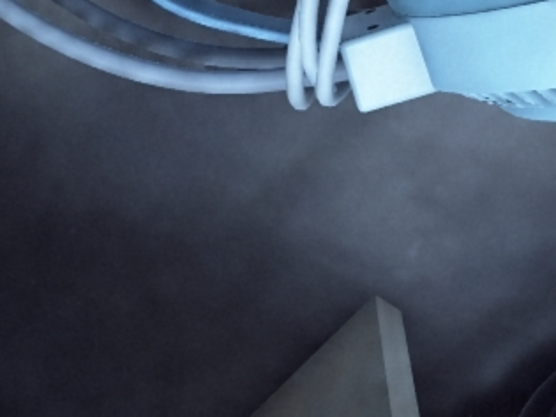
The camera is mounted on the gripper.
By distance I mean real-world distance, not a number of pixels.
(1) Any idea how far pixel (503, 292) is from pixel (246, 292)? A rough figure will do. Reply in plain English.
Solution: Estimated: 9 cm.
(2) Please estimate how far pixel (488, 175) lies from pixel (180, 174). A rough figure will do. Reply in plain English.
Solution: approx 10 cm
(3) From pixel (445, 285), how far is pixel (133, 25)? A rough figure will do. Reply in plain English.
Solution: 15 cm or so.
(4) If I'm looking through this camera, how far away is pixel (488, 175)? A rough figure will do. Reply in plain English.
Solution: About 29 cm from the camera.
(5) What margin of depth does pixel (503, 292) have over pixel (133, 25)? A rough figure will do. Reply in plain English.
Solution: 9 cm.
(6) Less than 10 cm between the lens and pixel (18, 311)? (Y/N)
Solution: N.
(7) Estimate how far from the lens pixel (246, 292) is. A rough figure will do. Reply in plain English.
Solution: 31 cm or so.
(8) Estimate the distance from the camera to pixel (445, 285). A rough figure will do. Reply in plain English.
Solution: Roughly 31 cm.
